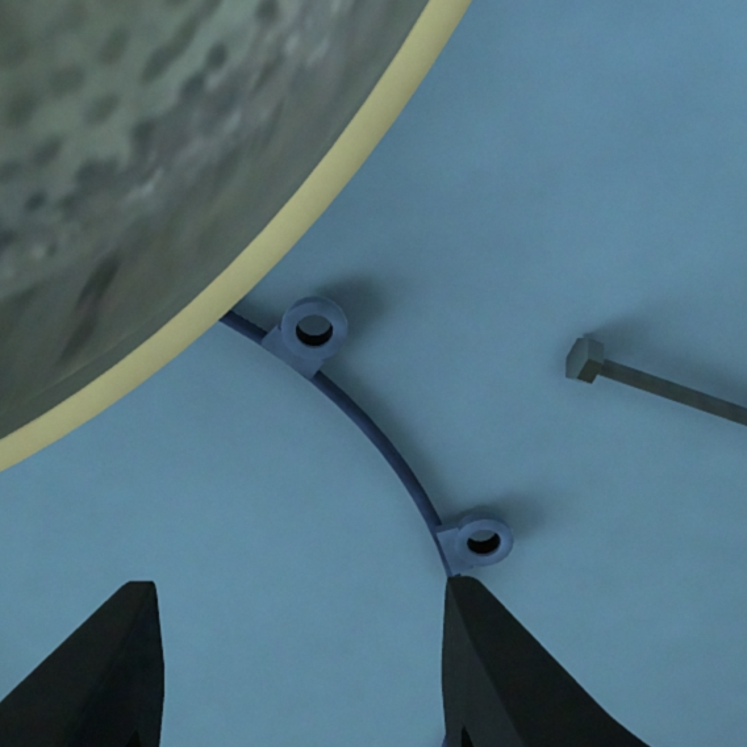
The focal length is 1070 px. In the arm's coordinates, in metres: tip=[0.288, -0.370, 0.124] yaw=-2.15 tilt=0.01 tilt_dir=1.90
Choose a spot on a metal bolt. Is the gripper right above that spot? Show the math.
Metal bolt: pixel (583, 351)
Going straight down, the gripper lands at: (314, 116)
Error right in the image ≈ 0.075 m
Error up in the image ≈ -0.067 m
Image right, in the arm's axes = (cos(yaw), sin(yaw)) = (cos(-2.15), sin(-2.15)) = (-0.547, -0.837)
Image up, in the arm's axes = (-sin(yaw), cos(yaw)) = (0.837, -0.547)
Move = error right × image right + error up × image up = 0.075 × (-0.547, -0.837) + (-0.067) × (0.837, -0.547) = (-0.097, -0.026) m
Goal = tip + move = (0.288, -0.370) + (-0.097, -0.026) = (0.191, -0.396) m
Length of the move = √((-0.097)² + (-0.026)²) = 0.100 m
Lined up (within 0.02 m)? 0.100 ≥ 0.02, so no
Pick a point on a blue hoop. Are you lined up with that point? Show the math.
Blue hoop: pixel (454, 546)
Going straight down, the gripper lands at: (314, 116)
Error right in the image ≈ 0.042 m
Error up in the image ≈ -0.137 m
Image right, in the arm's axes = (cos(yaw), sin(yaw)) = (cos(-2.15), sin(-2.15)) = (-0.547, -0.837)
Image up, in the arm's axes = (-sin(yaw), cos(yaw)) = (0.837, -0.547)
Move = error right × image right + error up × image up = 0.042 × (-0.547, -0.837) + (-0.137) × (0.837, -0.547) = (-0.138, 0.040) m
Goal = tip + move = (0.288, -0.370) + (-0.138, 0.040) = (0.150, -0.330) m
Length of the move = √((-0.138)² + 0.040²) = 0.144 m
Lined up (within 0.02 m)? 0.144 ≥ 0.02, so no
